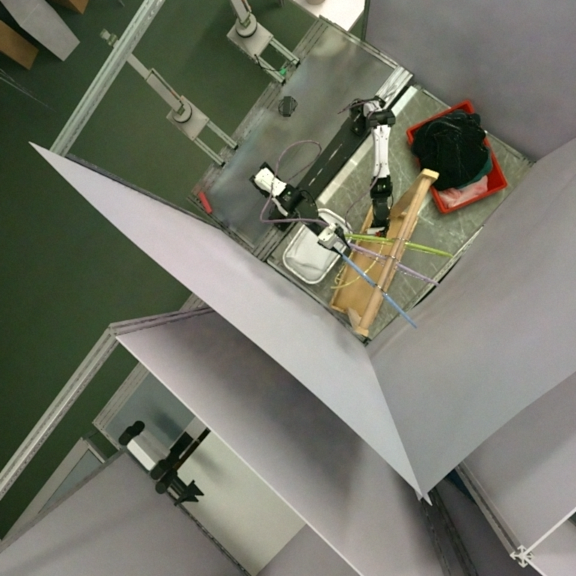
<question>Between the green hanger at (433, 250) and the pink cloth at (474, 188), what's the distance? Answer in a sentence.</question>
<answer>The actual distance between the green hanger at (433, 250) and the pink cloth at (474, 188) is close to 1.9 ft.</answer>
<question>What's the distance to the spot at (340, 161) from the camera position? Answer in a sentence.</question>
<answer>Relative to the camera, the spot at (340, 161) sits at a depth of 4.7 ft.</answer>
<question>Taking depth into account, what's the distance between the black garment at (451, 138) and the red plastic basket at (499, 179)? Answer in a sentence.</question>
<answer>The distance of the black garment at (451, 138) from the red plastic basket at (499, 179) is about 1.0 ft.</answer>
<question>Where along the depth axis is the black garment at (451, 138), counting from the camera? Answer in a sentence.</question>
<answer>Seen from the camera, the black garment at (451, 138) lies at a depth of 3.9 ft.</answer>
